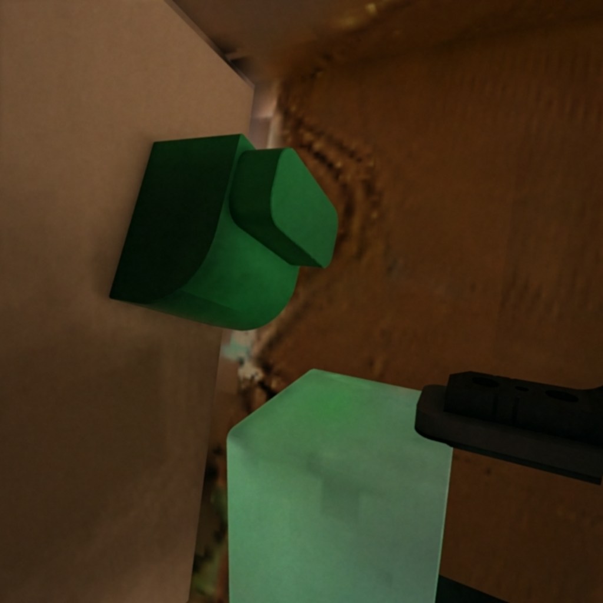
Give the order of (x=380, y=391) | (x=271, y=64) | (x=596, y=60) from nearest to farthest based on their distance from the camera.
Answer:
(x=380, y=391) < (x=596, y=60) < (x=271, y=64)

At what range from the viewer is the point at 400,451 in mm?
83

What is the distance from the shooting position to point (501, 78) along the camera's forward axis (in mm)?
148

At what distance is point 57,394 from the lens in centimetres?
11.8

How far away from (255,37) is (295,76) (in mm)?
32

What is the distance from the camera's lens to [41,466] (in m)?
0.116

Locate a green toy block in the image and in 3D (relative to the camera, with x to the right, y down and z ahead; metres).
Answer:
[204, 201], at (-0.032, -0.033, 0.121)

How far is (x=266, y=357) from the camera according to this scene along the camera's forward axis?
18.5 cm

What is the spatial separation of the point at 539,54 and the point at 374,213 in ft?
0.282

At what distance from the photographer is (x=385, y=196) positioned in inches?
6.49

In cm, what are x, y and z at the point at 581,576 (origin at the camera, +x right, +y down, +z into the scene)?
(10.0, 9.9, 13.1)

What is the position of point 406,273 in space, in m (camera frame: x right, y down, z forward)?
(0.046, -0.012, 0.160)

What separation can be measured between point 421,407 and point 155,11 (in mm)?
163

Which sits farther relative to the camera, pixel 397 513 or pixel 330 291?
pixel 330 291

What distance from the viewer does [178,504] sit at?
0.178 meters

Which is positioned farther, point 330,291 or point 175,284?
point 330,291

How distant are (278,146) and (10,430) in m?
0.160

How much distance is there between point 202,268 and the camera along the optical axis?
116 mm
